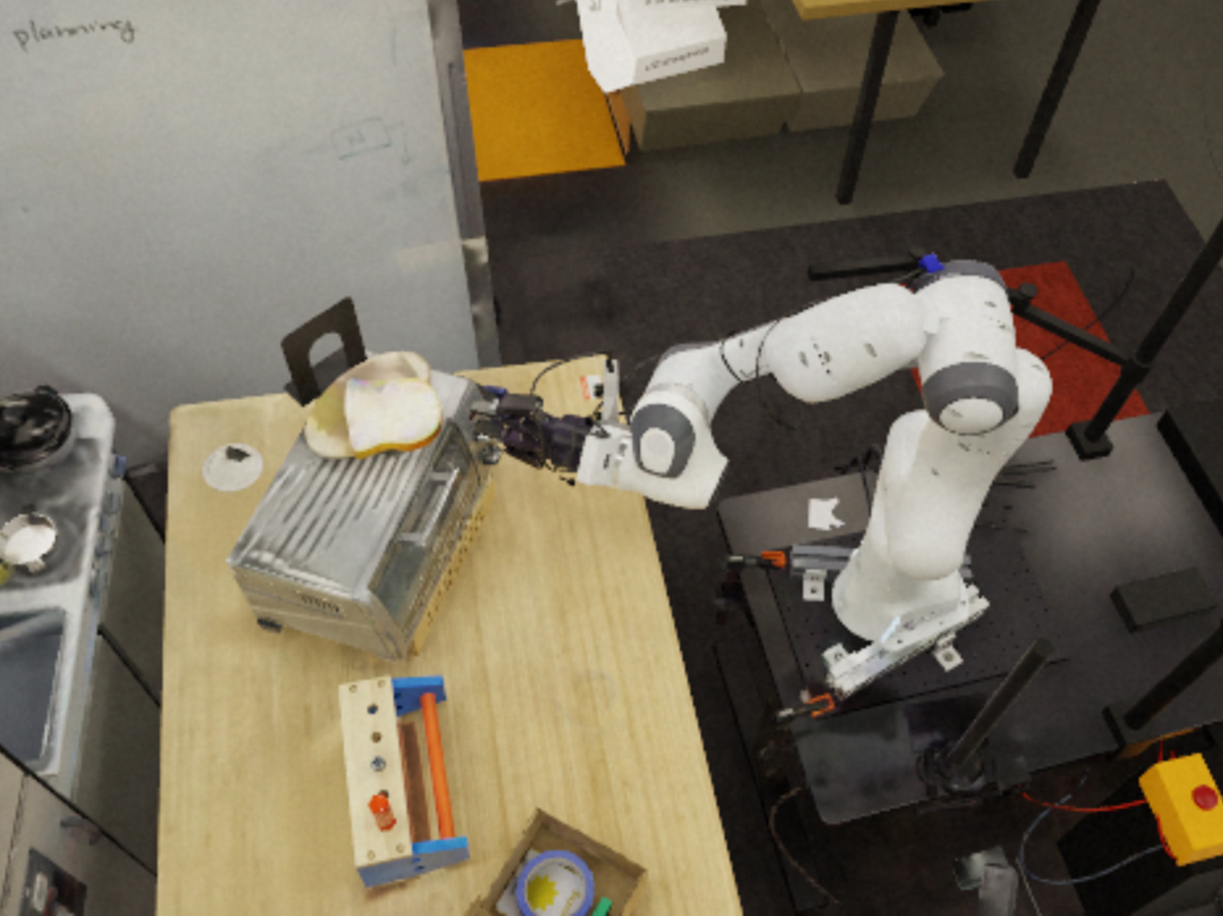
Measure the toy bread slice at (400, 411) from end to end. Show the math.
True span ≈ 13.1 cm
Edges: (346, 420), (440, 405)
Span in the image = √((440 − 346)² + (420 − 405)²) = 95 px
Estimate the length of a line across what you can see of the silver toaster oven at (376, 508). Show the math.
True span ≈ 28.3 cm
Edges: (283, 464), (456, 547)
Span in the image = √((456 − 283)² + (547 − 464)²) = 192 px
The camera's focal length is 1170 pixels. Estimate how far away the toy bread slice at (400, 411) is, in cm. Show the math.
Distance = focal length × true span ÷ span in the image = 1170 × 13.1 ÷ 95 = 161.3 cm
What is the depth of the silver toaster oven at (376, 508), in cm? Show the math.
Distance = focal length × true span ÷ span in the image = 1170 × 28.3 ÷ 192 = 172.5 cm
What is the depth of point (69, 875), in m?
1.637
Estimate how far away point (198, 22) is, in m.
1.885
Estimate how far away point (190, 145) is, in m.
2.057
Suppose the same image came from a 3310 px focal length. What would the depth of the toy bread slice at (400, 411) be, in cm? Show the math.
Distance = focal length × true span ÷ span in the image = 3310 × 13.1 ÷ 95 = 456.4 cm
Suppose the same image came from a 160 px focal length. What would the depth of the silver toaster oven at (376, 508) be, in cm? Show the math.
Distance = focal length × true span ÷ span in the image = 160 × 28.3 ÷ 192 = 23.6 cm
